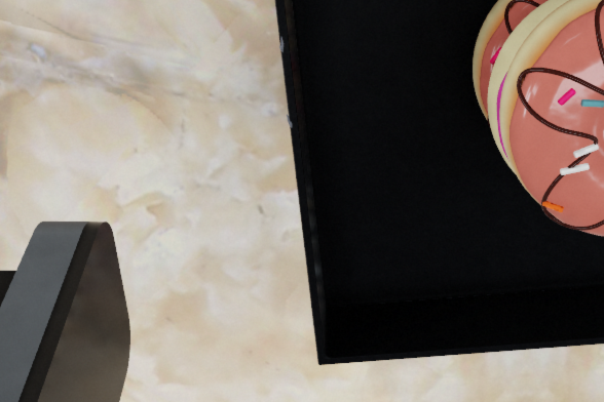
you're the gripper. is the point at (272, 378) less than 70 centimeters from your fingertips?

yep

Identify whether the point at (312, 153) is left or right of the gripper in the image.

left

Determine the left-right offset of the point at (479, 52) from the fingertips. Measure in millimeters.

31 millimeters to the right

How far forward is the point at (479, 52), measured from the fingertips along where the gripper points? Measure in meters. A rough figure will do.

approximately 0.13 meters

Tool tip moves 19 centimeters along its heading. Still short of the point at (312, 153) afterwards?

nope

